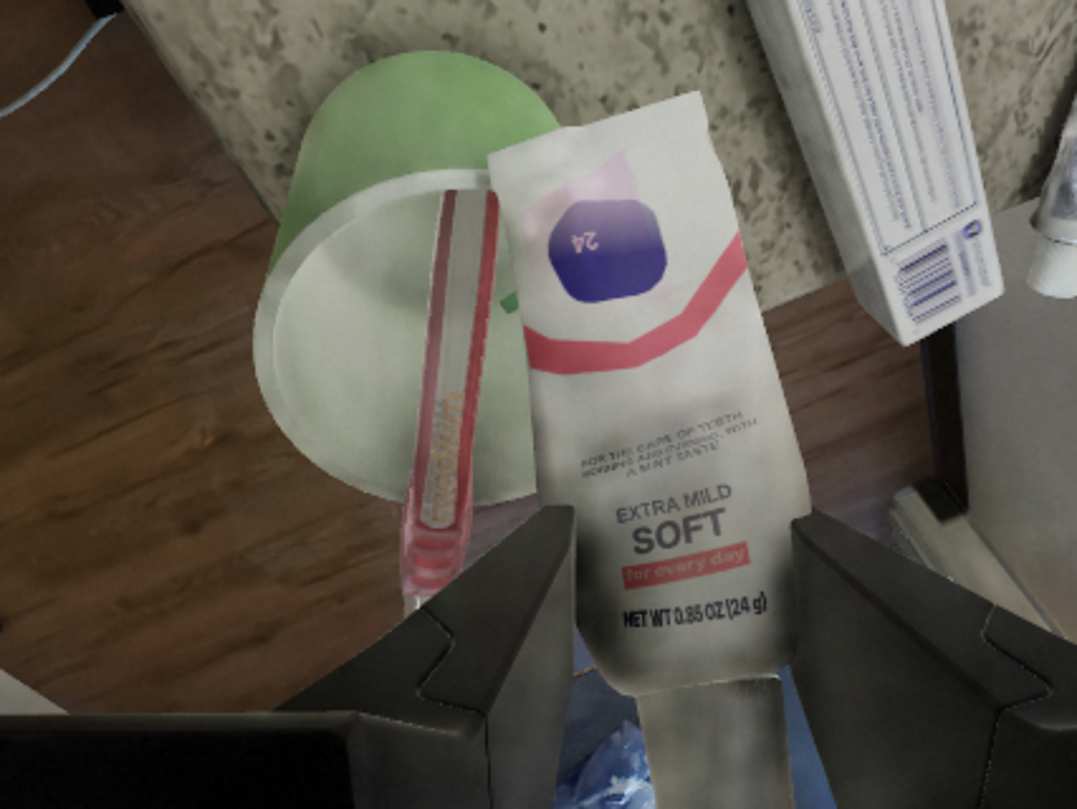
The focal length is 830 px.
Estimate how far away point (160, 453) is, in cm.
126.5
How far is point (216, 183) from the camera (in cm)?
104.2
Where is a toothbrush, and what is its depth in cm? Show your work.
Position in the image: (438, 542)
Edge pixels: (420, 400), (477, 406)
Span in pixels = √((477 − 420)² + (406 − 400)²) = 57 px
Real span ≈ 1.2 cm
Depth = focal length × real span ÷ span in pixels = 830 × 1.2 ÷ 57 = 17.5 cm
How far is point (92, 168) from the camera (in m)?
1.00
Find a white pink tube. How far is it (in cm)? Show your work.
Position in the image: (628, 221)
Edge pixels: (534, 436), (775, 371)
Span in pixels = √((775 − 534)² + (436 − 371)²) = 250 px
Real span ≈ 3.4 cm
Depth = focal length × real span ÷ span in pixels = 830 × 3.4 ÷ 250 = 11.3 cm
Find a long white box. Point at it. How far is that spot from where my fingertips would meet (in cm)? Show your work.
Where the fingertips would meet: at (667, 542), depth ≈ 11.0 cm
Long white box: at (868, 112), depth ≈ 20.7 cm
Forward = object depth − fingertip depth = 20.7 − 11.0 = 9.7 cm
Right of the fingertips ≈ 5.7 cm
Down from the fingertips ≈ -9.1 cm
Distance = √(forward² + right² + down²) = √(9.7² + 5.7² + (-9.1)²) = 14.5 cm
